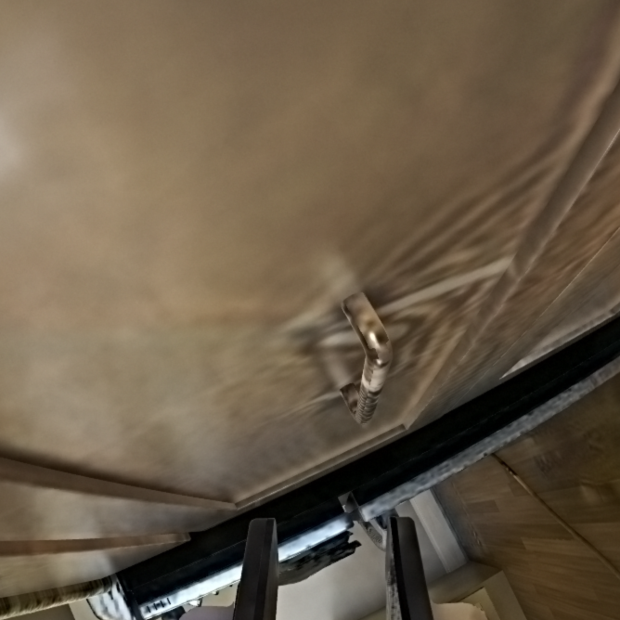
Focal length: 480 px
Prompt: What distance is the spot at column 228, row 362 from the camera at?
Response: 5.5 inches.

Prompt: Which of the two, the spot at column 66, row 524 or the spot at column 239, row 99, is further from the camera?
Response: The spot at column 66, row 524.

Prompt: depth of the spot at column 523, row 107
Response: 3.5 inches.

